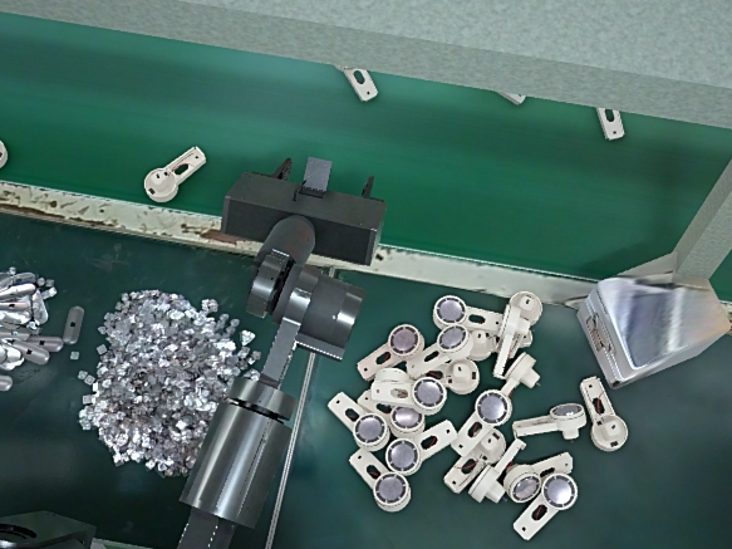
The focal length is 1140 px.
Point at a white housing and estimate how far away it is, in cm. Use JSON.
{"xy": [166, 187], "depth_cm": 157.5}
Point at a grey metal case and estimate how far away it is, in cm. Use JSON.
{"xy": [634, 317], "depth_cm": 136.1}
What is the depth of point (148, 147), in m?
1.622
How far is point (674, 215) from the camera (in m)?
1.603
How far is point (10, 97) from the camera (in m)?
1.650
